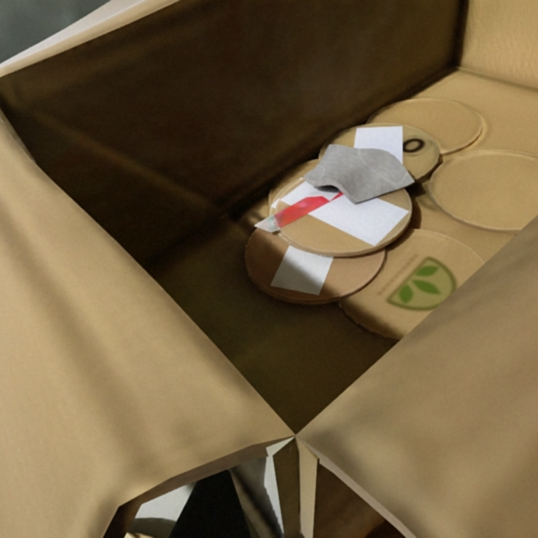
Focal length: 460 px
What's the camera's distance to the grey curved sheet located at <389, 175>? Use centimeters. Answer: About 19.4 cm
The length of the grey curved sheet located at <389, 175> is what? Use centimeters. Answer: About 4.5 cm
